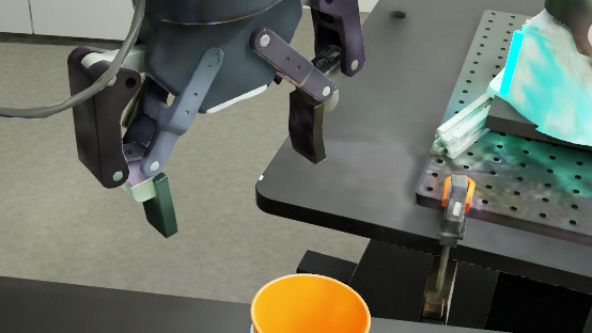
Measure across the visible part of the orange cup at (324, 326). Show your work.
Physical span ≈ 7.6 cm
Endpoints: (253, 326), (369, 326)
Span in the image = 369 − 253 = 116 px
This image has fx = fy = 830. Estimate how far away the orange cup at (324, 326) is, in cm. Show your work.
Distance from the camera = focal length × physical span / span in the image = 830 × 7.6 / 116 = 54.4 cm
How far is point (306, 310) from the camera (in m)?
0.585
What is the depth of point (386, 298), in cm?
149.3
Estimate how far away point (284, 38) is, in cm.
38.7
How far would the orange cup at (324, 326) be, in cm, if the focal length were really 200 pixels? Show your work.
Distance from the camera = focal length × physical span / span in the image = 200 × 7.6 / 116 = 13.1 cm
